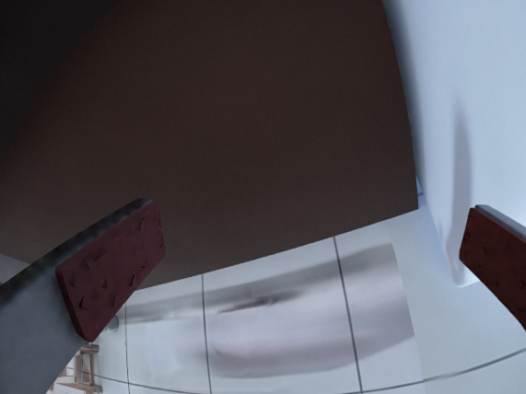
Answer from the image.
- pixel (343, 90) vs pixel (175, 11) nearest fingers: pixel (175, 11)
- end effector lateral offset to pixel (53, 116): 32.7 centimetres left
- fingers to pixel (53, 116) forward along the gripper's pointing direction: 21.7 centimetres
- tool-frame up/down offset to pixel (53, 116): 5.9 centimetres up
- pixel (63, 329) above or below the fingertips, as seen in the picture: below
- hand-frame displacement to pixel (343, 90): 4.8 centimetres right, then 6.4 centimetres up, then 29.8 centimetres forward
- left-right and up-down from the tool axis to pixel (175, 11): 12.3 centimetres left, then 14.0 centimetres up
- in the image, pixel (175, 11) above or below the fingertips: above
